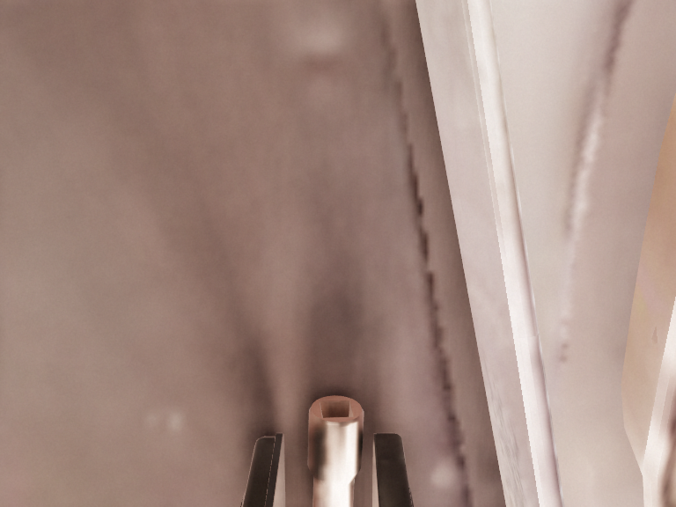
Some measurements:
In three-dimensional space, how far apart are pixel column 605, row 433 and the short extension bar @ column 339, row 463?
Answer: approx 6.5 centimetres
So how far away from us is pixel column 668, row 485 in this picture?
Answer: The depth is 14.4 centimetres.
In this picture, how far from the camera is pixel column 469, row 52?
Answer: The depth is 11.5 centimetres.
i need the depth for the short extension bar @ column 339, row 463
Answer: 16.8 centimetres.
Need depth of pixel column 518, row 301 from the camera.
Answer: I'd estimate 12.2 centimetres.
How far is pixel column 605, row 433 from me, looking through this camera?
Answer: The depth is 18.5 centimetres.
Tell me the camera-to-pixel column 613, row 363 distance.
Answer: About 18.1 centimetres from the camera.
